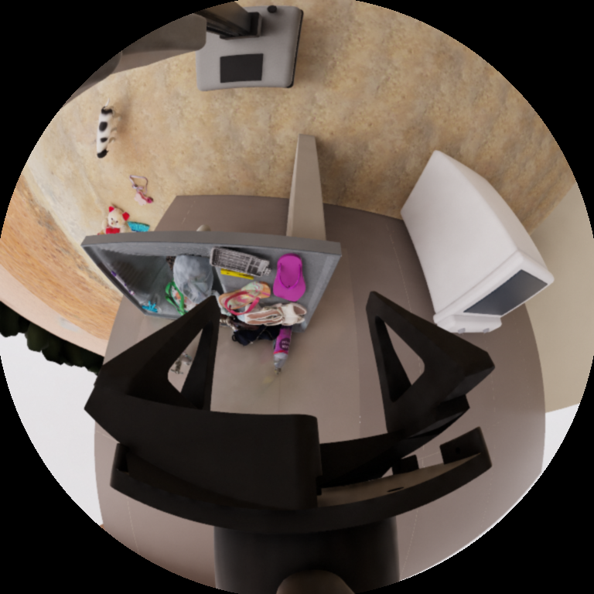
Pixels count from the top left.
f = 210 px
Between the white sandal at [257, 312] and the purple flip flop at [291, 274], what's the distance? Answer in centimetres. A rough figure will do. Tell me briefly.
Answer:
24 cm or so.
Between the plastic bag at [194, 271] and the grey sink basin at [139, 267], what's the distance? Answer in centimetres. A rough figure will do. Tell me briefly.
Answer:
32 cm or so.
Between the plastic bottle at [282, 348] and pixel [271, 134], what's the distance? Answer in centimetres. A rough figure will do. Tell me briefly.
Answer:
123 cm or so.
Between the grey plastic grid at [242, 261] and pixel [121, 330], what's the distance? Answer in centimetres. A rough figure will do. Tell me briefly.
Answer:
91 cm or so.
